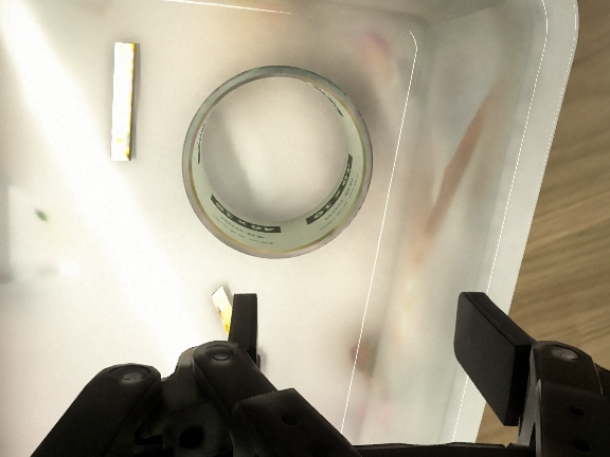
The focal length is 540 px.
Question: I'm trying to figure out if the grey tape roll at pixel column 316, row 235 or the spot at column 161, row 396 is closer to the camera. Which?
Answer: the spot at column 161, row 396

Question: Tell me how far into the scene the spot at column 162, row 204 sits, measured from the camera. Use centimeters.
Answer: 28.1 centimeters

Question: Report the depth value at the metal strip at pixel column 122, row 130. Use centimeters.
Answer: 26.3 centimeters

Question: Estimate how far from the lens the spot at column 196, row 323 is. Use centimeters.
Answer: 30.3 centimeters

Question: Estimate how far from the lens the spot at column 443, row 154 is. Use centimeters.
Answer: 24.7 centimeters

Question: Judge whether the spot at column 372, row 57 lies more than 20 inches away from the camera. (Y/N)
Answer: N

